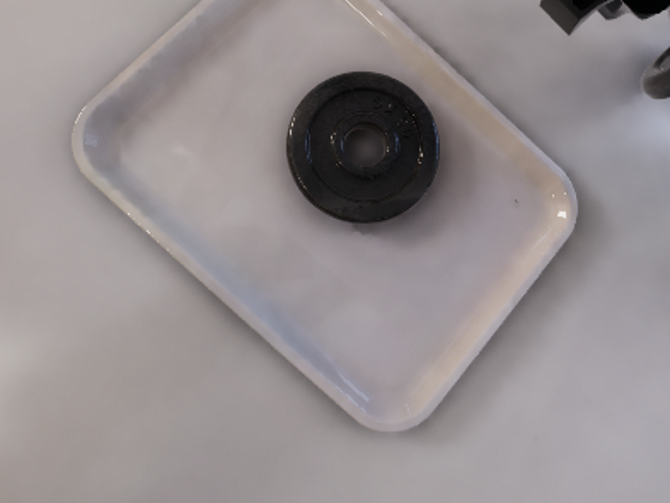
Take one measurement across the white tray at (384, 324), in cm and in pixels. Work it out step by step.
Real size ≈ 26.6 cm
Opposite edges: (168, 30), (496, 330)
Size in the image = sqrt((496 - 168)^2 + (330 - 30)^2) = 445 px
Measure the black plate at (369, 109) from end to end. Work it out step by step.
Real size ≈ 9.2 cm
Opposite edges: (363, 71), (363, 224)
Size in the image = 224 - 71 = 153 px
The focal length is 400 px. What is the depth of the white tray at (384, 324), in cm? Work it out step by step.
Depth = focal length * real size / size in the image = 400 * 26.6 / 445 = 23.9 cm
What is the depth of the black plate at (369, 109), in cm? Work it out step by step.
Depth = focal length * real size / size in the image = 400 * 9.2 / 153 = 24.1 cm
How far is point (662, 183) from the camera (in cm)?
28.2
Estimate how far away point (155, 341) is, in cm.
23.1
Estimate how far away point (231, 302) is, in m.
0.23
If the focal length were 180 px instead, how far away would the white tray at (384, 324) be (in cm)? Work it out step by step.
Depth = focal length * real size / size in the image = 180 * 26.6 / 445 = 10.8 cm
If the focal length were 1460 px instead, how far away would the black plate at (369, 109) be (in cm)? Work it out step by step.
Depth = focal length * real size / size in the image = 1460 * 9.2 / 153 = 87.8 cm
